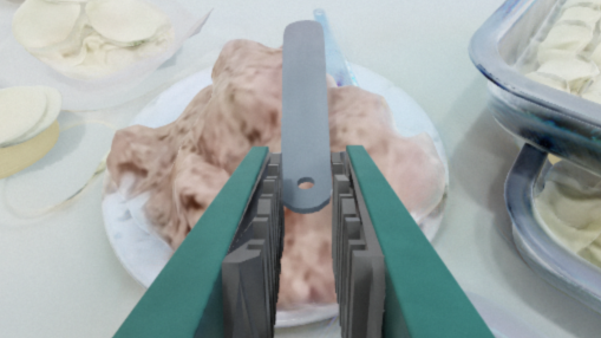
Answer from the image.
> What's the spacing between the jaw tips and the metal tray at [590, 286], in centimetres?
roughly 14.0 cm
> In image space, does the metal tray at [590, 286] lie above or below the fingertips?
below
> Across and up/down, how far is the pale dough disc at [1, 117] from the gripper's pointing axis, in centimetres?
left by 22.3 cm / down by 1.7 cm
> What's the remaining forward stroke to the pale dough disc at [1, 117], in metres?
roughly 0.151 m
